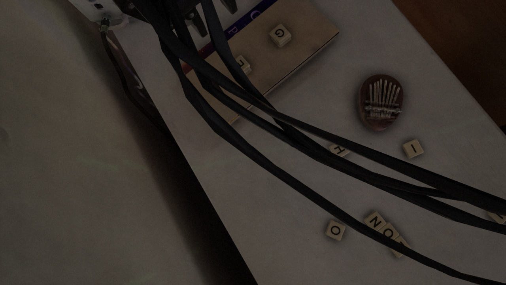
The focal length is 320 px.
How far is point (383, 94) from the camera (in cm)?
39.7
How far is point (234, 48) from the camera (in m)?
0.425
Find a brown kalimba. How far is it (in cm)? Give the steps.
Location: (374, 94)
Edge pixels: (380, 74), (380, 130)
Size in pixels = 130 - 74 = 56 px
Physical size ≈ 7.2 cm
Distance = focal length * physical size / size in pixels = 320 * 7.2 / 56 = 41.1 cm
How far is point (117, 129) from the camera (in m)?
0.418
